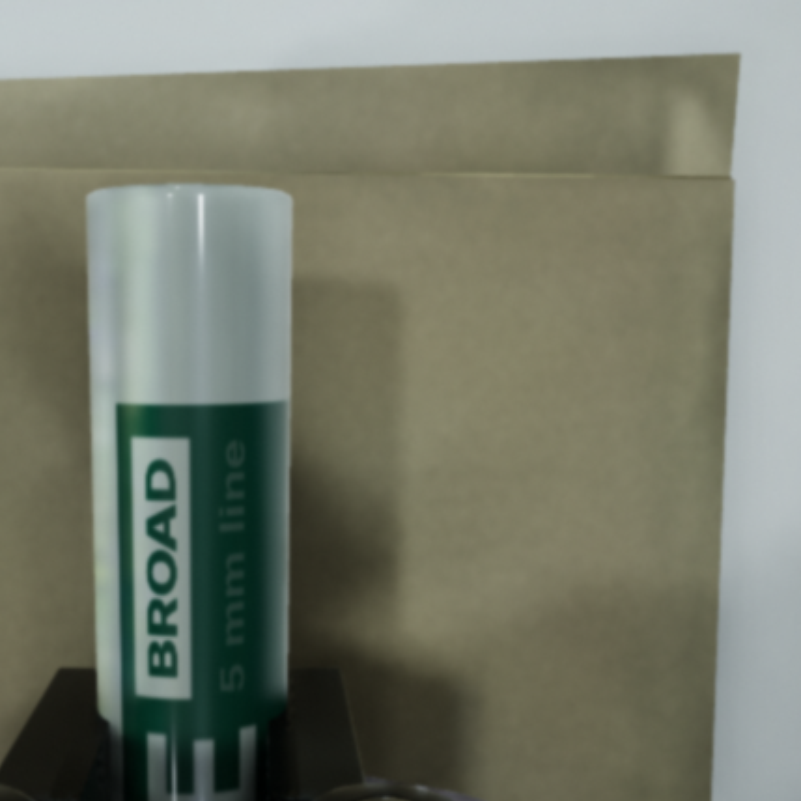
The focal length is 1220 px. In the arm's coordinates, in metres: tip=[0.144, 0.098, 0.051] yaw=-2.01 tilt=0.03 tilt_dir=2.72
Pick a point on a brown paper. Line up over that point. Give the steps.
Brown paper: at (525, 112)
Going straight down, the gripper lands at: (213, 662)
Gap right in the picture ≈ 0.040 m
Gap up in the picture ≈ 0.072 m
Picture right, in the arm's axes = (cos(yaw), sin(yaw)) = (cos(-2.01), sin(-2.01)) = (-0.425, -0.905)
Picture up, in the arm's axes = (-sin(yaw), cos(yaw)) = (0.905, -0.425)
Move = gap right * picture right + gap up * picture up = 0.040 * (-0.425, -0.905) + 0.072 * (0.905, -0.425) = (0.048, -0.067) m
New position = tip + move = (0.144, 0.098) + (0.048, -0.067) = (0.192, 0.031) m
Distance to move = sqrt(0.048^2 + (-0.067)^2) = 0.082 m
Lined up already (within 0.02 m)? 0.082 >= 0.02, so no
